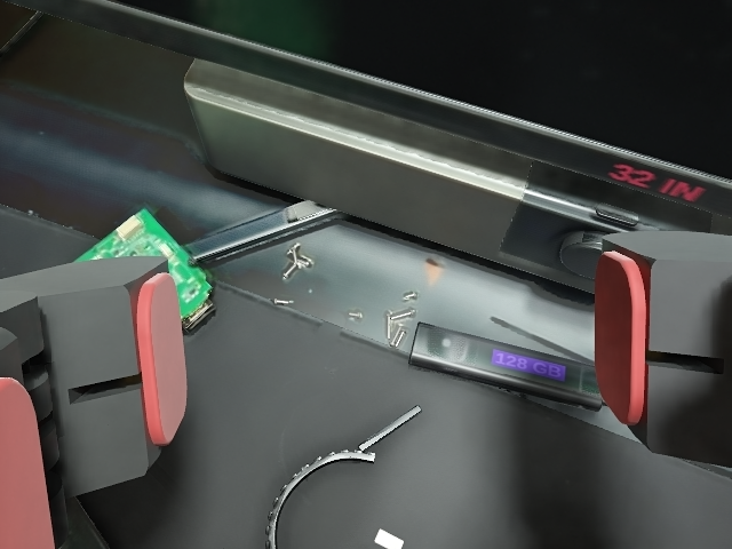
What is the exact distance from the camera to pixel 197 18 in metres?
0.22

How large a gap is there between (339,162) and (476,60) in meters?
0.09

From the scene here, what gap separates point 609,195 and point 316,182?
12.6 centimetres

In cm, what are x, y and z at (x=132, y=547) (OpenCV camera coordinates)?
(-9.4, 11.0, 26.1)

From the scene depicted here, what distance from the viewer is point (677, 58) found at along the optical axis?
169 mm

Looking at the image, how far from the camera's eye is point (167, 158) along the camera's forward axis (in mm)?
335

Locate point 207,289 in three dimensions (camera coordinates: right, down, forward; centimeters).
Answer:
(-7.1, 0.7, 28.9)

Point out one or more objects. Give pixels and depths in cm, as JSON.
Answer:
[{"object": "curved toothed strip", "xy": [343, 455], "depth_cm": 26.7}, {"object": "black stick", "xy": [472, 350], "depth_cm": 28.6}]

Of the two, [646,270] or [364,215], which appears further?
[364,215]

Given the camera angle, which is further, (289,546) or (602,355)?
(289,546)

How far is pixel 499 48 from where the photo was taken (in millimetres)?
188

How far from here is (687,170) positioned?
0.672 feet

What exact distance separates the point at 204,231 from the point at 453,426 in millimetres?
151

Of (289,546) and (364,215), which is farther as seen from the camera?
(364,215)

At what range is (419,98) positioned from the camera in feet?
0.72

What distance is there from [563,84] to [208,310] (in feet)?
0.58

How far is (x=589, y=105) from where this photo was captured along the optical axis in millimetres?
196

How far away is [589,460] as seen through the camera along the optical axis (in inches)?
10.85
